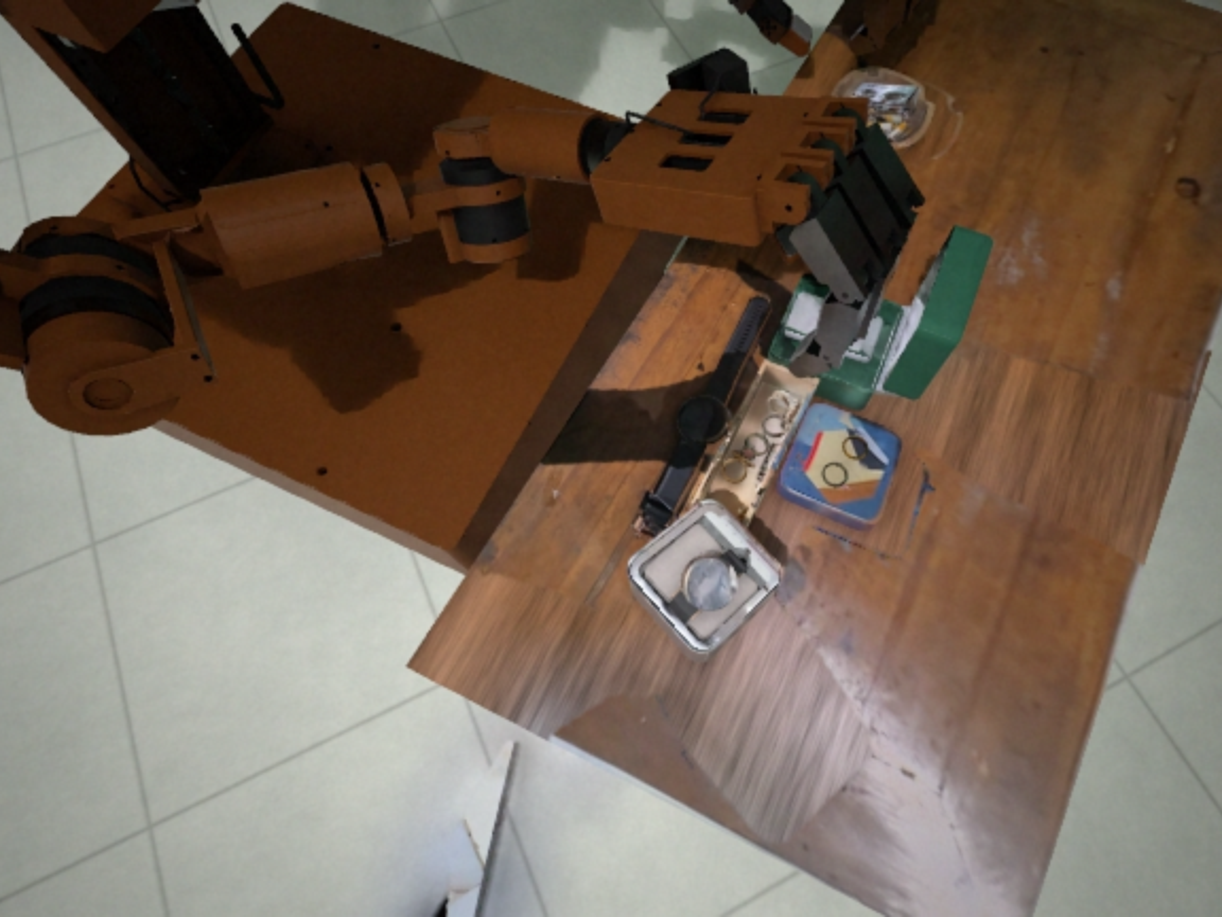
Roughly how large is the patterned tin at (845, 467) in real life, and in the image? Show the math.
Physical size ≈ 8.9 cm
Opposite edges: (791, 444), (890, 486)
Size in pixels = sqrt((890 - 791)^2 + (486 - 444)^2) = 108 px
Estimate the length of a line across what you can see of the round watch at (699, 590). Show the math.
Physical size ≈ 6.4 cm
Opposite edges: (675, 615), (735, 555)
Size in pixels = sqrt((735 - 675)^2 + (615 - 555)^2) = 85 px
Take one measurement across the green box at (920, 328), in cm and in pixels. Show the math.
Physical size ≈ 16.7 cm
Opposite edges: (846, 407), (988, 257)
Size in pixels = sqrt((988 - 846)^2 + (407 - 257)^2) = 207 px
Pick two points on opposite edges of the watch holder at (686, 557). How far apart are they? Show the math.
Physical size ≈ 5.8 cm
Opposite edges: (654, 587), (711, 535)
Size in pixels = sqrt((711 - 654)^2 + (587 - 535)^2) = 77 px
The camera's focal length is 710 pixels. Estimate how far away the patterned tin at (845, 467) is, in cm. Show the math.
Distance from the camera = focal length * physical size / size in pixels = 710 * 8.9 / 108 = 58.5 cm
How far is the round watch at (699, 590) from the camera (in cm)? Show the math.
Distance from the camera = focal length * physical size / size in pixels = 710 * 6.4 / 85 = 53.5 cm
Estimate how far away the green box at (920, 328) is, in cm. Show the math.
Distance from the camera = focal length * physical size / size in pixels = 710 * 16.7 / 207 = 57.3 cm
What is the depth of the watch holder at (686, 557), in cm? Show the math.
Distance from the camera = focal length * physical size / size in pixels = 710 * 5.8 / 77 = 53.5 cm
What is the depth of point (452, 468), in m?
0.73
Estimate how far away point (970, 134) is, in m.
0.77
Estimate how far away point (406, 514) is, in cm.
70.9
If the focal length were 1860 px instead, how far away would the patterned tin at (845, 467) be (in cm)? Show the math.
Distance from the camera = focal length * physical size / size in pixels = 1860 * 8.9 / 108 = 153.3 cm
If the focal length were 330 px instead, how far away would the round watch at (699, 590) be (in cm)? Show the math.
Distance from the camera = focal length * physical size / size in pixels = 330 * 6.4 / 85 = 24.8 cm
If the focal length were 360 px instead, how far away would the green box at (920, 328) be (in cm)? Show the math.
Distance from the camera = focal length * physical size / size in pixels = 360 * 16.7 / 207 = 29.0 cm
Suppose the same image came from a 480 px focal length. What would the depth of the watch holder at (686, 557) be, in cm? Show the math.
Distance from the camera = focal length * physical size / size in pixels = 480 * 5.8 / 77 = 36.2 cm
